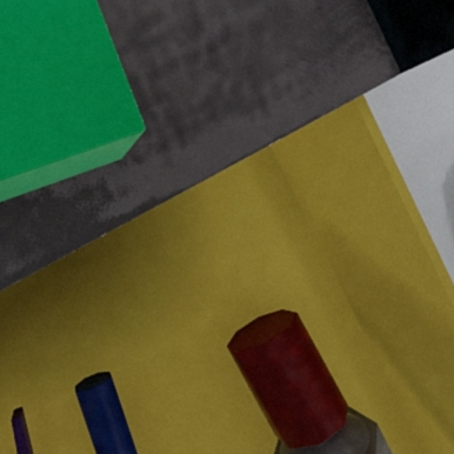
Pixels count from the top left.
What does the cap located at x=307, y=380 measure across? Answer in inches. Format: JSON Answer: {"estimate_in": 0.9}
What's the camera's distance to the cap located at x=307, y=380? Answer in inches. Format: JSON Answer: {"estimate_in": 4.7}
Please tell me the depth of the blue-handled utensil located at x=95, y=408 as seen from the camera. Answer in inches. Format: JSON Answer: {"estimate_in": 4.8}
